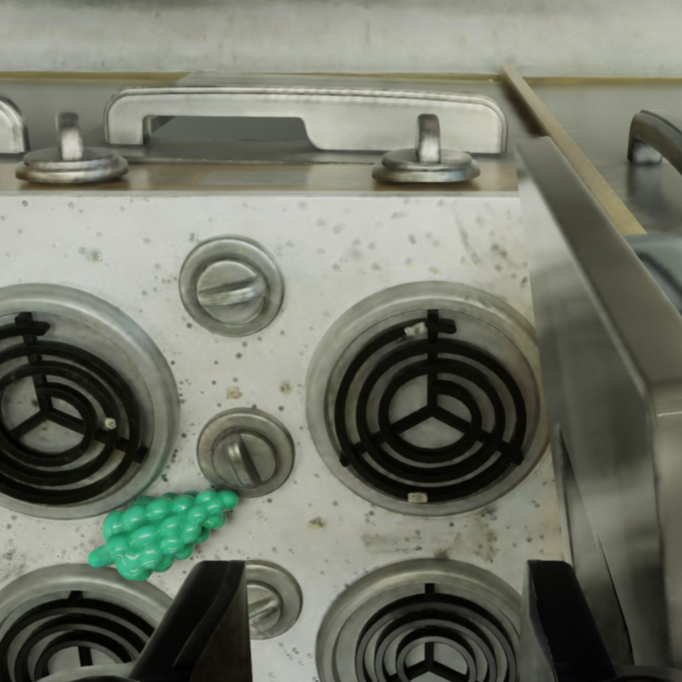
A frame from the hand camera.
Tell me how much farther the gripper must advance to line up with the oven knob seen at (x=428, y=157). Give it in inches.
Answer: Close to 16.1 in.
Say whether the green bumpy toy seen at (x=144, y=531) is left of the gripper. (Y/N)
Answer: Y.
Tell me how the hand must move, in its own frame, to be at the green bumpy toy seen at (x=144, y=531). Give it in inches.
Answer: It's 5.6 in left, 5.0 in down and 15.0 in forward in the gripper's frame.
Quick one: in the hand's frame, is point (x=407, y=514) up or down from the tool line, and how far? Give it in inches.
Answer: The up/down move of the end effector in its own frame that lines it up with point (x=407, y=514) is 5.0 in down.
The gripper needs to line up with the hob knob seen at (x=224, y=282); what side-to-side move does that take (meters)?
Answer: Should be 0.093 m left.
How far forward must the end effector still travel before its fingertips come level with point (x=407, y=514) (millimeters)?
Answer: Approx. 406 mm.
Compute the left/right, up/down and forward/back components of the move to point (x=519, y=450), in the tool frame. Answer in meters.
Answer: The fingertips will meet point (x=519, y=450) after a gripper-frame move of 0.058 m right, 0.087 m down and 0.398 m forward.
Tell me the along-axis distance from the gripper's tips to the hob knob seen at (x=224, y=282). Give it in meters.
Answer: Estimated 0.376 m.
